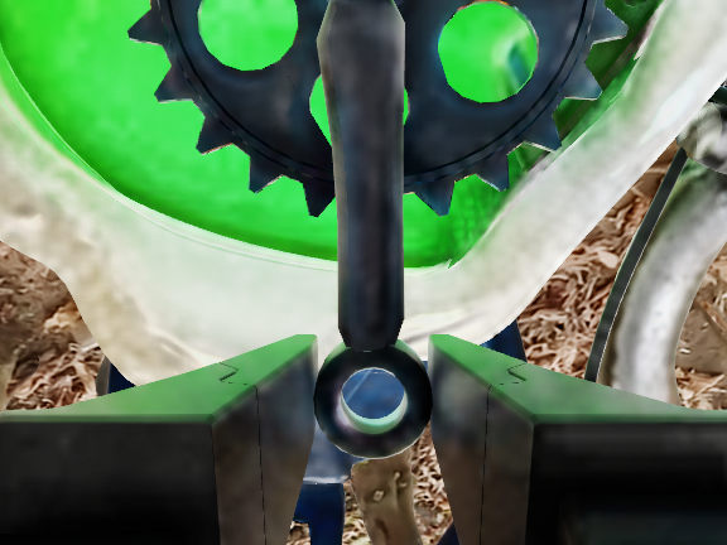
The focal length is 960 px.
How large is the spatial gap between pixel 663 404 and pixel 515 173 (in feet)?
0.422

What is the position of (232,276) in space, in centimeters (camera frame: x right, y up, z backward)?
(-3.2, -0.1, -23.3)

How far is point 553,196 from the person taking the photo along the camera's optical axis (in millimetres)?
229

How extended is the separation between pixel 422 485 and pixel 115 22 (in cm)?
191.5

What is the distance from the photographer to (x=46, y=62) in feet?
0.759

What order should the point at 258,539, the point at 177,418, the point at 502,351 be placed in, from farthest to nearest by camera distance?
the point at 502,351, the point at 258,539, the point at 177,418

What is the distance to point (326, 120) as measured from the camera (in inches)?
11.15

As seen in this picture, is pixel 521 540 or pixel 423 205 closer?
pixel 521 540

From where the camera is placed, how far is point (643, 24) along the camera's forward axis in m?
0.205

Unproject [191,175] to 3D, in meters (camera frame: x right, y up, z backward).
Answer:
(-0.044, 0.025, -0.248)

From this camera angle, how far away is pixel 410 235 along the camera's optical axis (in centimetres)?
26.3

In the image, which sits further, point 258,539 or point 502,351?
point 502,351

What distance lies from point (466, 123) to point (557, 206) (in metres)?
0.056

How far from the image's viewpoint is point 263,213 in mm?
254

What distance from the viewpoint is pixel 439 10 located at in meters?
0.179

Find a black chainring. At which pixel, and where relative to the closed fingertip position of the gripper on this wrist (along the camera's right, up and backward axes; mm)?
(256, 107), offset (-24, 46, -1)

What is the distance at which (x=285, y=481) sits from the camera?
0.482 ft

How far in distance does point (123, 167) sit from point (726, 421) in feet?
0.550
